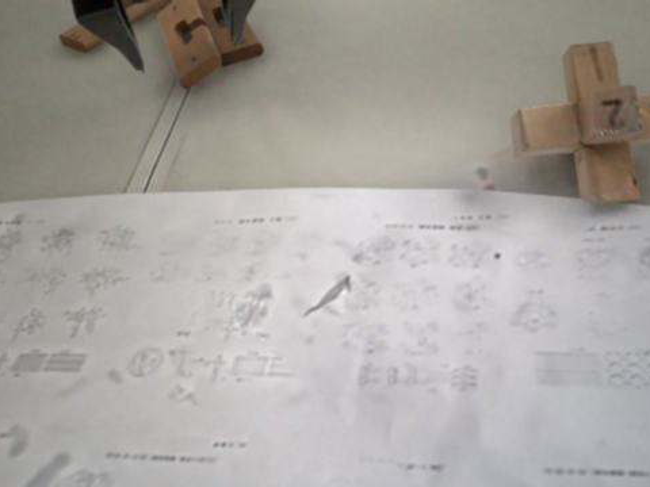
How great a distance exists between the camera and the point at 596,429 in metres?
0.307

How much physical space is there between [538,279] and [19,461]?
0.691 ft

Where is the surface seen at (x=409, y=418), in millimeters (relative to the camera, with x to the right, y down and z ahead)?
(30, 63, 326)

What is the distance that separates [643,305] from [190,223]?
207 millimetres

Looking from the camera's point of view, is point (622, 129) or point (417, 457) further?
point (622, 129)

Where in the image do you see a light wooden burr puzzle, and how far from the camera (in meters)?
[592,123], 0.368 meters

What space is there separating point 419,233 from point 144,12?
0.995 ft

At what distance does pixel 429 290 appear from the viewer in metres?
0.373

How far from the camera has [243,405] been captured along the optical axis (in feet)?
1.133

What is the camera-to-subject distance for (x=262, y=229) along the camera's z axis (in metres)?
0.419

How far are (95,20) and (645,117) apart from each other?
261 mm

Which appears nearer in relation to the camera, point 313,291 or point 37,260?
point 313,291

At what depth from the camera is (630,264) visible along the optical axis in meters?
0.364

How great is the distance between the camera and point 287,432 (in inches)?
13.04

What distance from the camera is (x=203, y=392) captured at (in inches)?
13.92

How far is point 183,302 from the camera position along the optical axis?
0.392 meters

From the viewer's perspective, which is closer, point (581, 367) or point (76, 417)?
point (581, 367)

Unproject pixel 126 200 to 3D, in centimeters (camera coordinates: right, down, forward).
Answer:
(-9.7, -2.1, 45.5)
